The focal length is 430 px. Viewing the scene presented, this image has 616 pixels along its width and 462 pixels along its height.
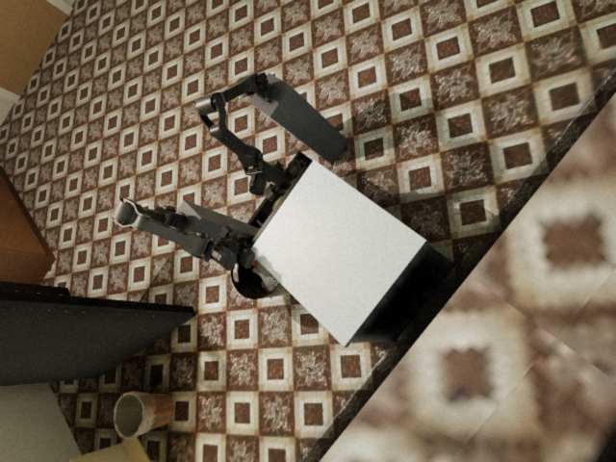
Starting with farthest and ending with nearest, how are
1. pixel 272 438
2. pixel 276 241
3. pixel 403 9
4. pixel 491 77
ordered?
pixel 403 9, pixel 272 438, pixel 491 77, pixel 276 241

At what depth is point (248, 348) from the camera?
6.910 feet

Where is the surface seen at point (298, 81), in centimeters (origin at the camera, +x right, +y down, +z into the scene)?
(-5.0, -81.2, 231.9)

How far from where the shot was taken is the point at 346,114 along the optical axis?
2.125 m

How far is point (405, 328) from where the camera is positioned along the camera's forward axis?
1.761m

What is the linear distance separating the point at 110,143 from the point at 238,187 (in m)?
1.288

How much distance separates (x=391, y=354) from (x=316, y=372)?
36.0 cm

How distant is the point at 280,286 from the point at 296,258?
1.254 ft

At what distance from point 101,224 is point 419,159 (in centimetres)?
215.3

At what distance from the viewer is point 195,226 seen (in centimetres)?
171.1

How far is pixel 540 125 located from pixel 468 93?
1.082 ft

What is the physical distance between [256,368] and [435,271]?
101.9 centimetres

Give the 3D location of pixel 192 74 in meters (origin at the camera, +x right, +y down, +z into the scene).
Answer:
(-0.745, -1.013, 2.769)

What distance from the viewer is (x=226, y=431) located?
81.33 inches

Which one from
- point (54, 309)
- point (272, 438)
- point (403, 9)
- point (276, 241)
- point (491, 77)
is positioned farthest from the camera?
point (403, 9)

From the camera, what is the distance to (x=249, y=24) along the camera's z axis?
261.0cm

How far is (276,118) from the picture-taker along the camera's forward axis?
5.476 ft

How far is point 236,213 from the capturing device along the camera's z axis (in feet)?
7.651

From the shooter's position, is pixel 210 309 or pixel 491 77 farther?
pixel 210 309

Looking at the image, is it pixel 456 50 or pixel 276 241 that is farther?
pixel 456 50

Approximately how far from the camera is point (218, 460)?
205.5 centimetres

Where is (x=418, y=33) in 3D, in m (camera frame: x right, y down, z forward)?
(0.523, -0.938, 2.029)
